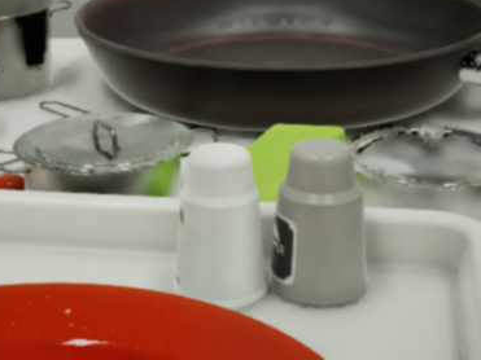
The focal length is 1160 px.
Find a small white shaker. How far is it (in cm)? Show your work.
Location: (235, 231)
Edges: (177, 248), (261, 247)
Size in the image = √((261 - 177)² + (248 - 247)²) = 84 px
Actual size ≈ 3.9 cm
Depth = focal length · actual size / size in the image = 1160 · 3.9 / 84 = 53.9 cm
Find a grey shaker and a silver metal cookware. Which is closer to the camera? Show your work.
Grey shaker: pixel (314, 266), depth ≈ 52.6 cm
Silver metal cookware: pixel (149, 140), depth ≈ 65.1 cm
Depths: 52.6 < 65.1
Closer to the camera: grey shaker
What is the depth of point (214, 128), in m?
0.791
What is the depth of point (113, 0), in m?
0.945
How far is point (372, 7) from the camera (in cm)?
98.4
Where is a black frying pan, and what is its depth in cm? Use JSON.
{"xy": [256, 80], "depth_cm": 73.5}
